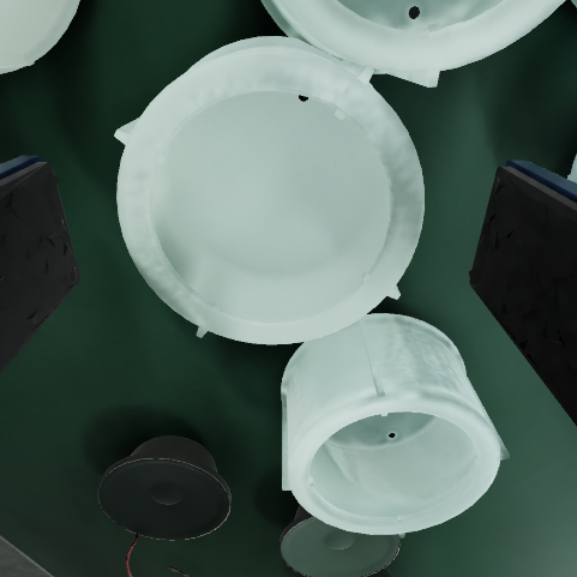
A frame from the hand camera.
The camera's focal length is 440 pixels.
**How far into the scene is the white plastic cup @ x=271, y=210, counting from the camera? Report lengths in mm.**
It's 123 millimetres away.

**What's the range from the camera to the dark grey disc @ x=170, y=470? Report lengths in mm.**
Approximately 163 millimetres.

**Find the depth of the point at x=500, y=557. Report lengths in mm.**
The camera is 226 millimetres from the point at x=500, y=557.

